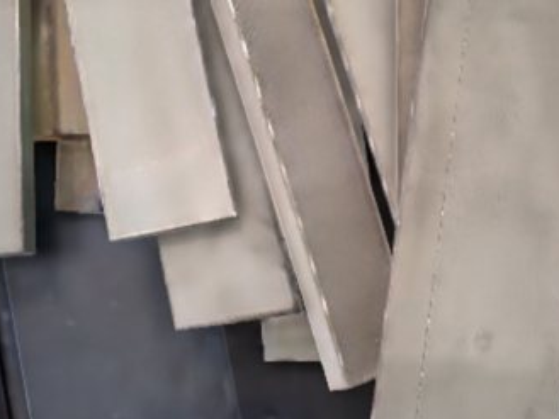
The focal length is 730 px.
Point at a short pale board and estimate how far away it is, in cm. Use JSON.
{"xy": [182, 160], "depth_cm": 35.5}
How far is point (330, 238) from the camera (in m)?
0.358
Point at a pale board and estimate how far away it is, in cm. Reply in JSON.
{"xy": [204, 260], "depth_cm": 36.3}
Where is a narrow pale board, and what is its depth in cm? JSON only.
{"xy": [282, 124], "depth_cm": 35.6}
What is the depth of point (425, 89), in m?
0.330
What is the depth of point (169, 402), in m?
0.406
